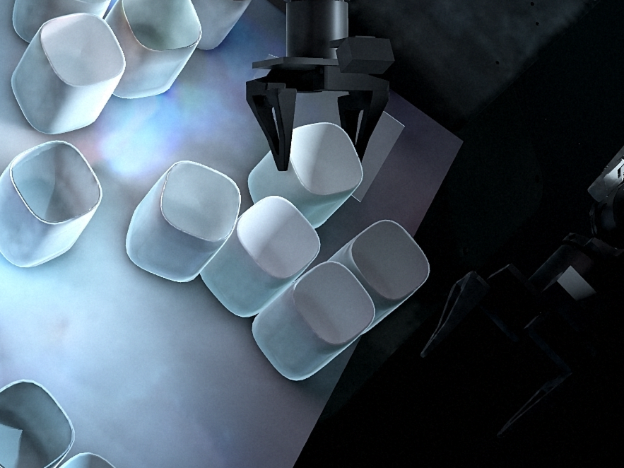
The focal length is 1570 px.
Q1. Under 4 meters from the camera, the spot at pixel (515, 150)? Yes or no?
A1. yes

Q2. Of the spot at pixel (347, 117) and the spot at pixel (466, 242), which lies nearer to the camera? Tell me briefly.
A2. The spot at pixel (347, 117) is in front.

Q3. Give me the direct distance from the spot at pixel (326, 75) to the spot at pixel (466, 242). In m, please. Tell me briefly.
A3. roughly 0.70 meters

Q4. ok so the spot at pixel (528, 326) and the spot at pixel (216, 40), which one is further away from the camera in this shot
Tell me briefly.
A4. The spot at pixel (216, 40), by depth.

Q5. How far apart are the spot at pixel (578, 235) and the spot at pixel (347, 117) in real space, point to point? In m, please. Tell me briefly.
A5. roughly 0.28 meters

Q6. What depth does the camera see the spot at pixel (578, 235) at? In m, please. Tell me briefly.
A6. I'd say 1.32 meters.

